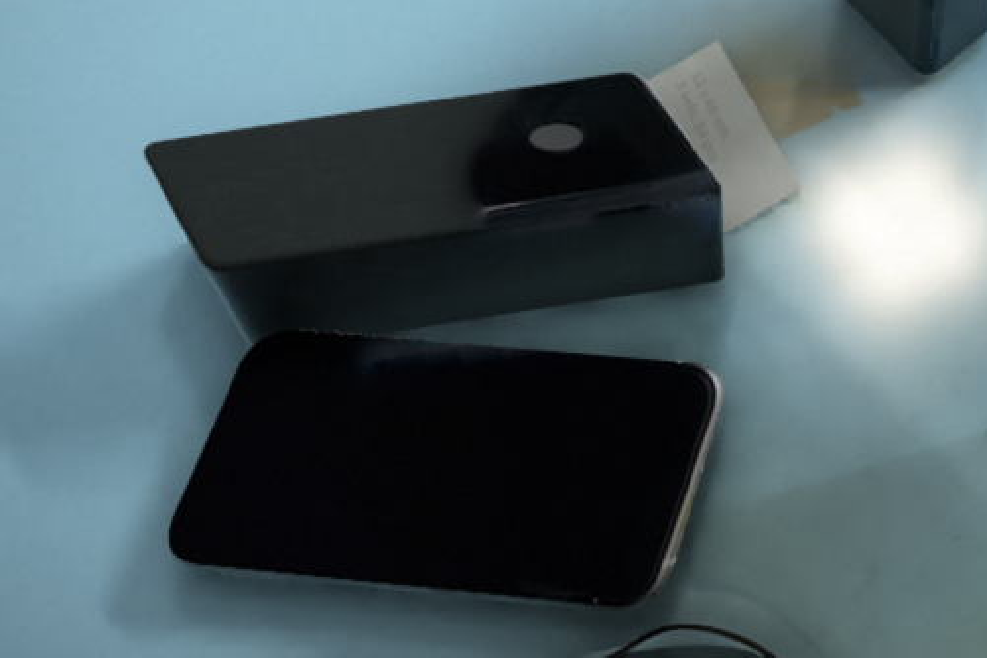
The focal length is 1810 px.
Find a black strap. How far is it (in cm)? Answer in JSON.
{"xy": [678, 631], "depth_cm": 50.2}
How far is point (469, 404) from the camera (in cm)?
54.7
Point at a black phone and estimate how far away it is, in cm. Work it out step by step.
Pixel: (570, 519)
Edges: (205, 441), (695, 491)
Apparent size = sqrt((695 - 205)**2 + (491 - 441)**2) = 493 px
Actual size ~ 14.9 cm
Depth = focal length * actual size / apparent size = 1810 * 14.9 / 493 = 54.7 cm
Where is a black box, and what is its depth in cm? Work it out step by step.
Pixel: (410, 290)
Edges: (227, 308), (722, 242)
Apparent size = sqrt((722 - 227)**2 + (308 - 242)**2) = 499 px
Actual size ~ 15.3 cm
Depth = focal length * actual size / apparent size = 1810 * 15.3 / 499 = 55.5 cm
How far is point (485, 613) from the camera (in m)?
0.538
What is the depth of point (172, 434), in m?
0.574
